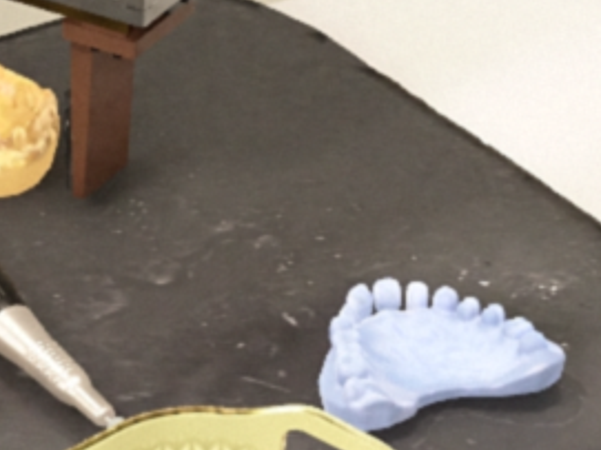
I want to know how far the yellow dental cast at (16,154) is from the camera. [cm] No need to be exact. Answer: ~218cm.
Say the depth of the blue dental cast at (449,346). [cm] No need to be exact. Answer: ~209cm.
Tell me how far it is between the surface at (218,176) and the surface at (69,353). [cm] No need to be exact. Answer: ~12cm.
What's the spatial distance between the yellow dental cast at (16,154) and the blue dental cast at (449,346)? [cm] No need to be exact. Answer: ~17cm.
Estimate the real-world distance between the surface at (460,431) and the surface at (205,258). [cm] No need to be exact. Answer: ~13cm.
what is distance of the surface at (559,442) to the camera
[cm] No need to be exact. Answer: ~206cm.
How far away from the viewer does the surface at (167,7) sit? [cm] No need to be exact. Answer: ~213cm.
The surface at (460,431) is how far from the camera? [cm] No need to be exact. Answer: ~206cm.
